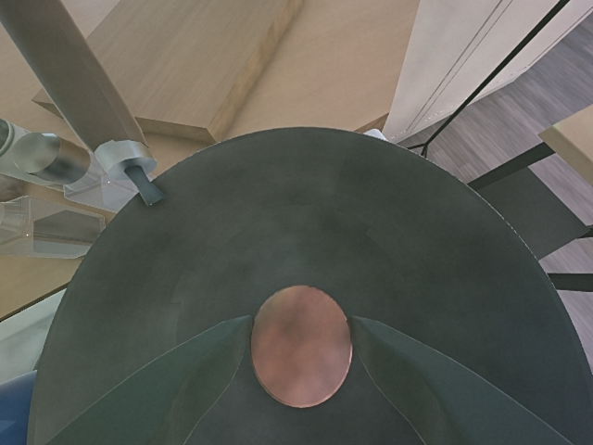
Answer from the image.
The point at (x=38, y=277) and the reddish-brown disc seen at (x=297, y=374) are 0.315 m apart.
The range from the camera to the point at (x=109, y=215) is 0.223 m.
In this image, the depth of the reddish-brown disc seen at (x=297, y=374) is roughly 0.100 m.
